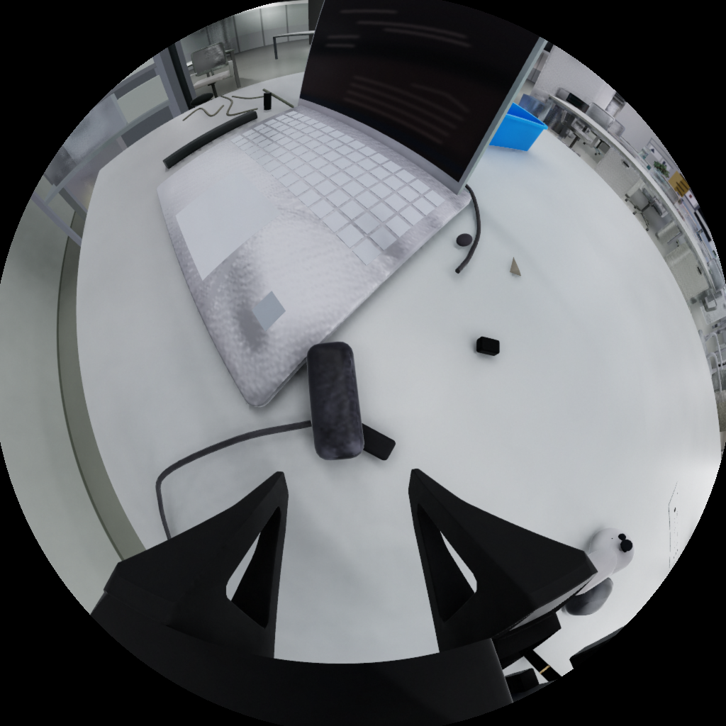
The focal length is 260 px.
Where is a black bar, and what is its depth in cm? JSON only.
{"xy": [228, 124], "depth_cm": 26.4}
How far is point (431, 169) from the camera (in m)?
0.231
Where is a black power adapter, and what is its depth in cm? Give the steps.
Pixel: (336, 430)
Endpoints: (344, 342), (356, 457)
Apparent size = √((356 - 344)² + (457 - 342)²) = 116 px
Actual size ≈ 6.7 cm
Depth = focal length · actual size / apparent size = 260 · 6.7 / 116 = 15.0 cm
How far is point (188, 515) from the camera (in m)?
0.149
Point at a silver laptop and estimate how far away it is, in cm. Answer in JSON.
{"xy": [345, 149], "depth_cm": 24.1}
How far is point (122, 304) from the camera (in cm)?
19.0
